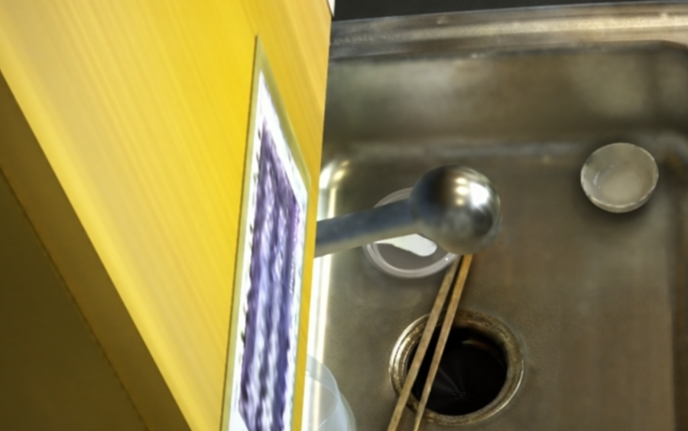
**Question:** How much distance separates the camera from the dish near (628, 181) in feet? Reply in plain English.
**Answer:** Maybe 6.2 feet.

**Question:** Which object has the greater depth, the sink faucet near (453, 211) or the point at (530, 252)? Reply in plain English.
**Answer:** The point at (530, 252).

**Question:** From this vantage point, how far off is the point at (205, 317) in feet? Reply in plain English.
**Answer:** 3.2 feet, roughly.

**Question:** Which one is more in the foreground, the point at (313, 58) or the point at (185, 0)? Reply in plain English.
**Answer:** It looks like the point at (185, 0) is nearer.

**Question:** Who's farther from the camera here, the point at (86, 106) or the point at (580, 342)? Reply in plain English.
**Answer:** The point at (580, 342), it's more distant.

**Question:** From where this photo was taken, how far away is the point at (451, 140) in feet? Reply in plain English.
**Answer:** Maybe 6.4 feet.

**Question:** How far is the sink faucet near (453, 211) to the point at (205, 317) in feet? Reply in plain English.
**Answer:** About 2.0 feet apart.

